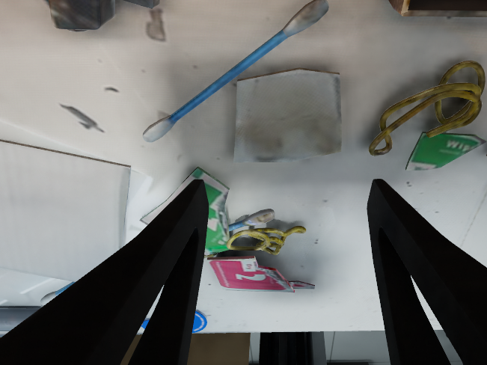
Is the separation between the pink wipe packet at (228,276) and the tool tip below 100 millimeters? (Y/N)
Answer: Y
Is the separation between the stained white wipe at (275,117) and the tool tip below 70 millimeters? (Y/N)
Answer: Y
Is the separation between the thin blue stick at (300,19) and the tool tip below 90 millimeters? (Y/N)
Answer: Y
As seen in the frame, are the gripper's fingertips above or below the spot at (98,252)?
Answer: above
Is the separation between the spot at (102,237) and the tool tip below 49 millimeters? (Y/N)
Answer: N
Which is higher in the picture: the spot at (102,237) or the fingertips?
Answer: the fingertips
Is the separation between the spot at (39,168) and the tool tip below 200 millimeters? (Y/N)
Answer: Y
